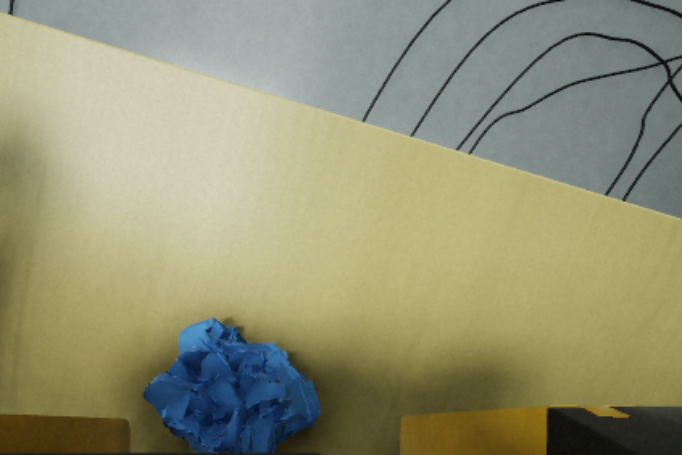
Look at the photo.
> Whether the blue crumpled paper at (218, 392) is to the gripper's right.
Nope.
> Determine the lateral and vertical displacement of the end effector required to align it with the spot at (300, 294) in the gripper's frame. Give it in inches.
Right by 0.4 inches; up by 1.6 inches.
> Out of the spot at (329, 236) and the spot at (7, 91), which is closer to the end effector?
The spot at (329, 236).
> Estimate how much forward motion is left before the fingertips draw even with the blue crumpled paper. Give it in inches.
Around 0.3 inches.
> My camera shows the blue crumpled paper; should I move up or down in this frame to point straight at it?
Up.
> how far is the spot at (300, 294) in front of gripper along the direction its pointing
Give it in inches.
Around 1.0 inches.
